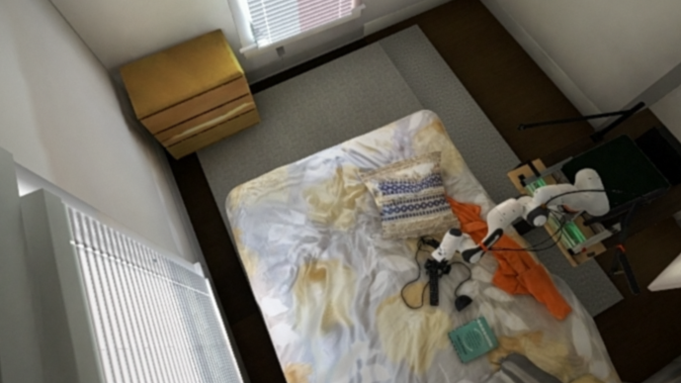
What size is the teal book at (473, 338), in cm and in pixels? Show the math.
True size: about 22.7 cm
Opposite edges: (455, 348), (491, 330)
Apparent size = sqrt((491 - 455)^2 + (348 - 330)^2) = 40 px
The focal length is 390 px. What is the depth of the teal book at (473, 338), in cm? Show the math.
Depth = focal length * true size / apparent size = 390 * 22.7 / 40 = 221.3 cm
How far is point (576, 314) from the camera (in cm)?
219.8
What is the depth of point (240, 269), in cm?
304.2
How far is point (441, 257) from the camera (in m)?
2.163
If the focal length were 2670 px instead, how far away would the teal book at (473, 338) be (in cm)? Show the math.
Depth = focal length * true size / apparent size = 2670 * 22.7 / 40 = 1515.2 cm
